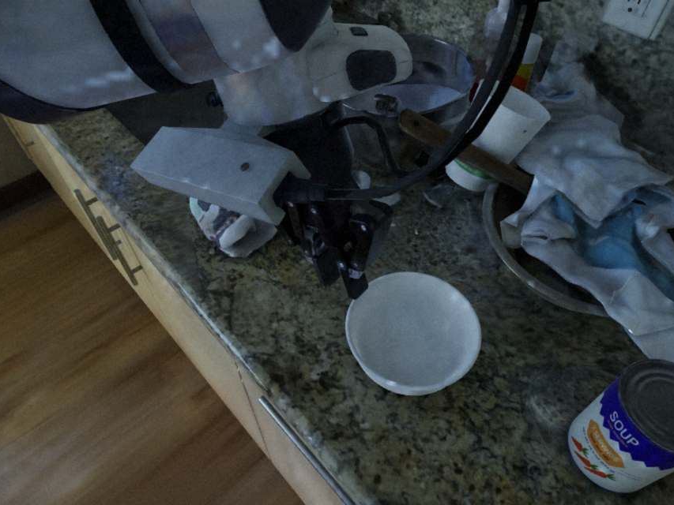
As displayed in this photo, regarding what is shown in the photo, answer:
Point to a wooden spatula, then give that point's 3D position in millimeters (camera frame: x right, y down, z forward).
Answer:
(497, 166), at (183, -98, 567)

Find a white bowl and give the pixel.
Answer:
[424, 312]

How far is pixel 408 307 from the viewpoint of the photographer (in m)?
0.524

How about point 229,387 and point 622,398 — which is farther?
point 229,387

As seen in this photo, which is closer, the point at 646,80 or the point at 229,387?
the point at 646,80

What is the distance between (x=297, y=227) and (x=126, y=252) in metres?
0.770

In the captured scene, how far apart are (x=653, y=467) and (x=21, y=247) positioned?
6.250 ft

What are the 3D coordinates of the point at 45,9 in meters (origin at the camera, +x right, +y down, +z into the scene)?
(-0.112, -0.093, 0.191)

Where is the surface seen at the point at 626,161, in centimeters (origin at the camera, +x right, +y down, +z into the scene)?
(33.0, -10.4, 56.6)

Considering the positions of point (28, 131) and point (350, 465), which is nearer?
point (350, 465)

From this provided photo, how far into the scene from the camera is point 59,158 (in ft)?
3.437

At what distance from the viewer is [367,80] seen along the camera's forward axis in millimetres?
315

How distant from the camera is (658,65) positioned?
63.0cm

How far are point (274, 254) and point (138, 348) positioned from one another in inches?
41.79

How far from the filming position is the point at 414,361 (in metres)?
0.503

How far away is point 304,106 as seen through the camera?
0.311 m

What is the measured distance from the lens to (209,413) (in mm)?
1360

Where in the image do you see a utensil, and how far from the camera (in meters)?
[397, 109], 0.529 meters

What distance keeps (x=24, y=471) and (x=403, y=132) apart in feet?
4.316

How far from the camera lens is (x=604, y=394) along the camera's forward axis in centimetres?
40.8
